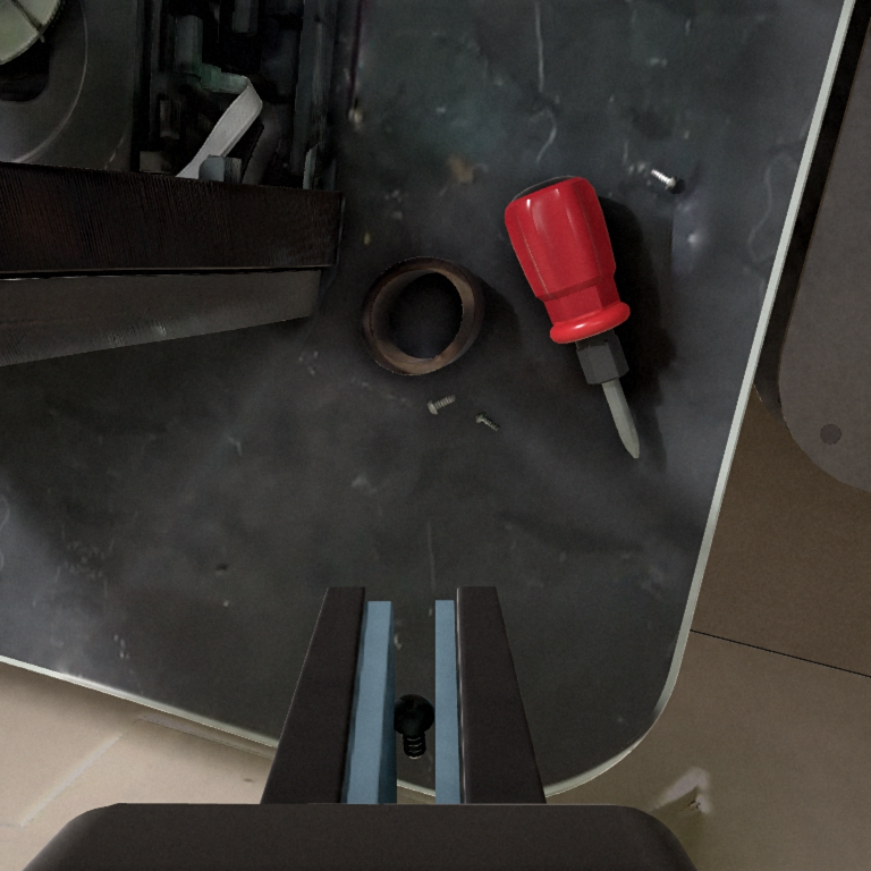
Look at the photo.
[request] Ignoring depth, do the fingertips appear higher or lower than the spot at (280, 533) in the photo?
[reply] lower
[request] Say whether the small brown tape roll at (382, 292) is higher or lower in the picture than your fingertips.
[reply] higher
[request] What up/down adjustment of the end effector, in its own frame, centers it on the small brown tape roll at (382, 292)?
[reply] down: 18 mm
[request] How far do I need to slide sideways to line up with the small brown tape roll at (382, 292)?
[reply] left: 15 mm
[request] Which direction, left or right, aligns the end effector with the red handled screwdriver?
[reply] right
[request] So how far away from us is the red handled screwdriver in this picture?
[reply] around 311 mm
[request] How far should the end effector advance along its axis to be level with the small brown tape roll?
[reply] around 232 mm
